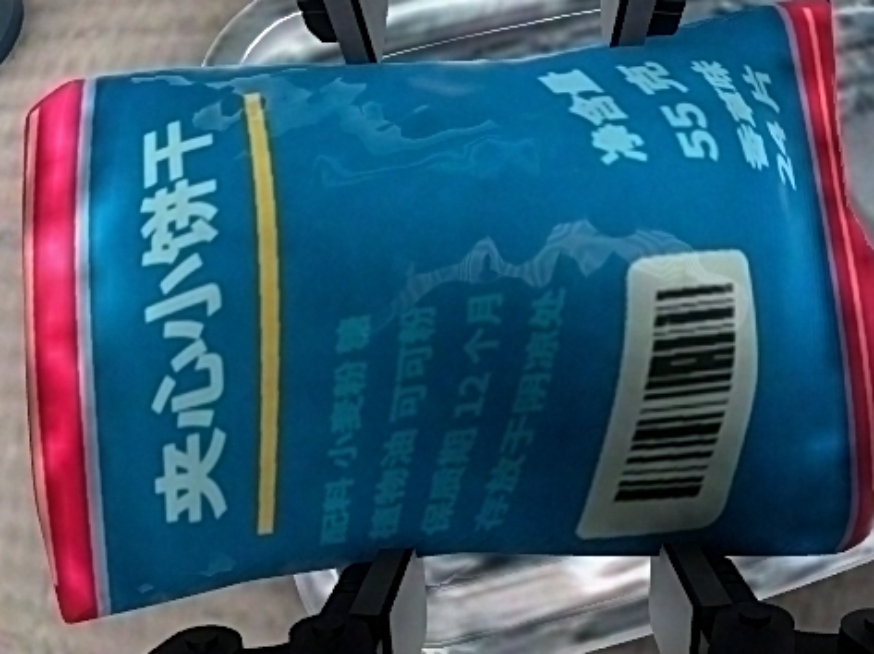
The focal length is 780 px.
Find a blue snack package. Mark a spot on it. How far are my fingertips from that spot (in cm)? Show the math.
Where the fingertips would meet: pixel (538, 586), depth: about 14.9 cm
Blue snack package: pixel (671, 309), depth: about 12.0 cm
Forward = object depth - fingertip depth = 12.0 - 14.9 = -2.9 cm
Right of the fingertips: about 2.0 cm
Down from the fingertips: about -5.3 cm
Total distance = sqrt(forward^2 + right^2 + down^2) = sqrt((-2.9)^2 + 2.0^2 + (-5.3)^2) = 6.4 cm
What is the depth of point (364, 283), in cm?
12.2
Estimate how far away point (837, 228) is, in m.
0.145
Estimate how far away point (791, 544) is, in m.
0.143
